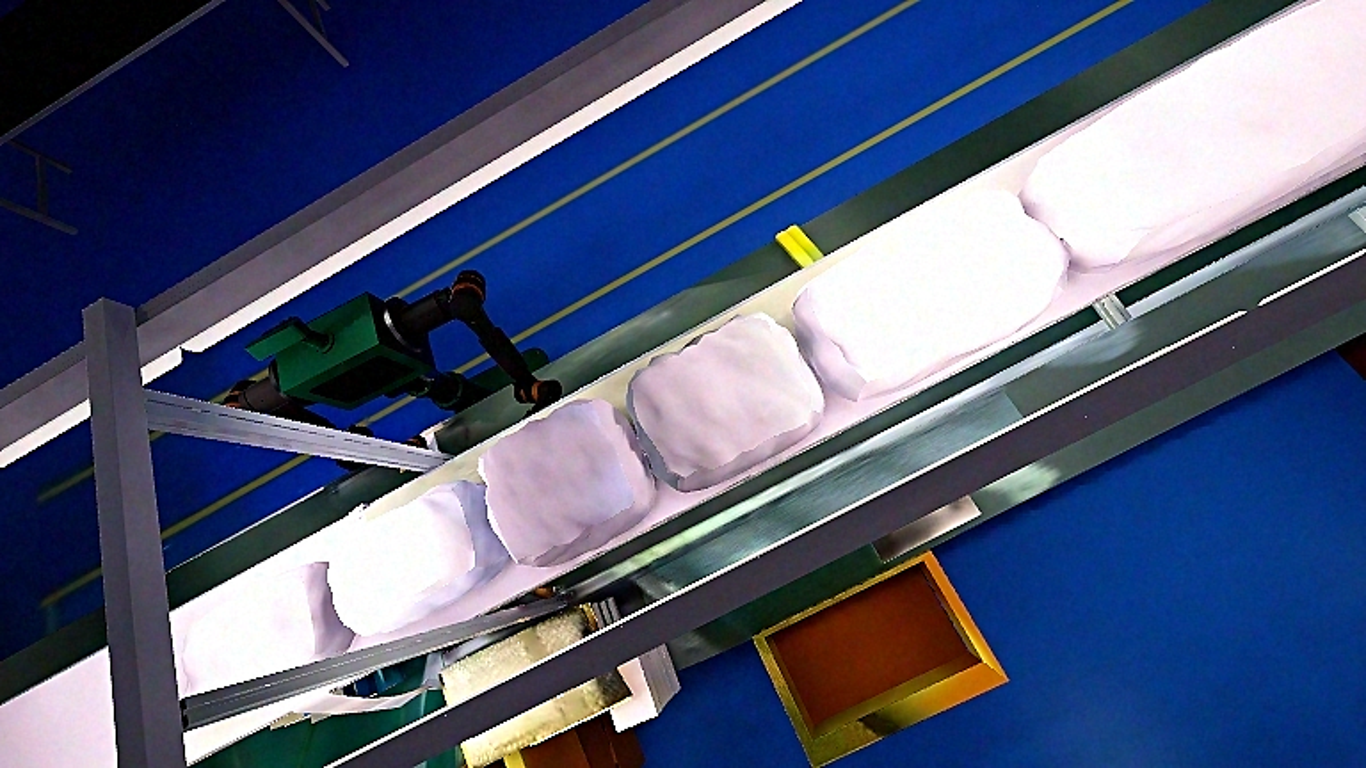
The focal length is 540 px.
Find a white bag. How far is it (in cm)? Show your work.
Pixel: (415, 557)
Opposite edges: (391, 510), (442, 607)
Apparent size = sqrt((442 - 391)^2 + (607 - 510)^2) = 110 px
Actual size ≈ 25.1 cm
Depth = focal length * actual size / apparent size = 540 * 25.1 / 110 = 123.2 cm
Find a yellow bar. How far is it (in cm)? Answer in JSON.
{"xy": [790, 240], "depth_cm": 177.1}
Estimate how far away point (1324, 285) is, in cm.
50.3
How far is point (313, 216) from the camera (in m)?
0.813
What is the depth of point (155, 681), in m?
0.641
